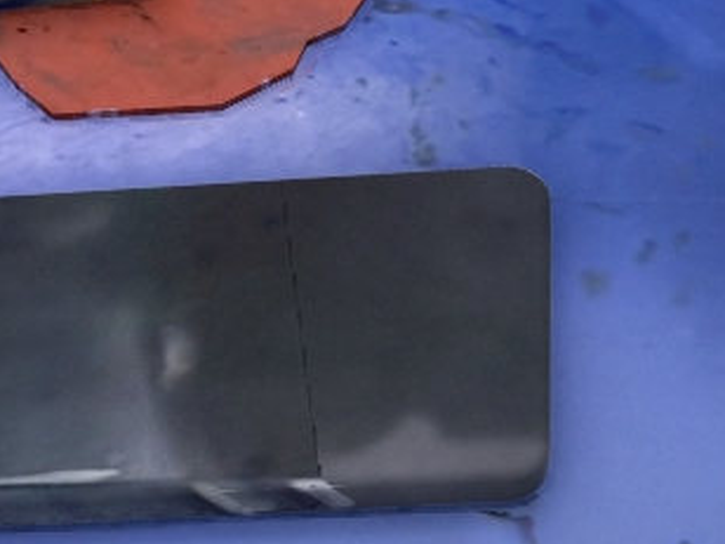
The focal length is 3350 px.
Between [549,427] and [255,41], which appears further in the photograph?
[255,41]

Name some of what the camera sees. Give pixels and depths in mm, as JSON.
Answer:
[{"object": "black phone", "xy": [311, 406], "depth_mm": 594}]

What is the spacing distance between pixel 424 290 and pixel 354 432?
3.5 centimetres

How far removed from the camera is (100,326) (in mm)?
605

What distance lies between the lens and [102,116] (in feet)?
2.138

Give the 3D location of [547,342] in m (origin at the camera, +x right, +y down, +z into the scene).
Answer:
(0.033, 0.013, 0.605)

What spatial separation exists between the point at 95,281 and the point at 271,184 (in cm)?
4.0

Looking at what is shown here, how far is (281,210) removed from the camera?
2.046 ft

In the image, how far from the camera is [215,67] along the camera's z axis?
65.8 centimetres

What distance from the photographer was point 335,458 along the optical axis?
58.6 cm

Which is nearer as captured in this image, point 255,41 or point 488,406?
point 488,406

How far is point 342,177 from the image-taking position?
0.629m

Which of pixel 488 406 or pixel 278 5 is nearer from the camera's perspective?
pixel 488 406

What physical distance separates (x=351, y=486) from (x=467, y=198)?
0.069 metres

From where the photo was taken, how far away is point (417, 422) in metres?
0.592

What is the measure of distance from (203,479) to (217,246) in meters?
0.054

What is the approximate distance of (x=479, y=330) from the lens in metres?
0.605

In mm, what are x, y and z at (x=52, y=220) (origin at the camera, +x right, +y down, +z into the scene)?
(-57, -10, 622)
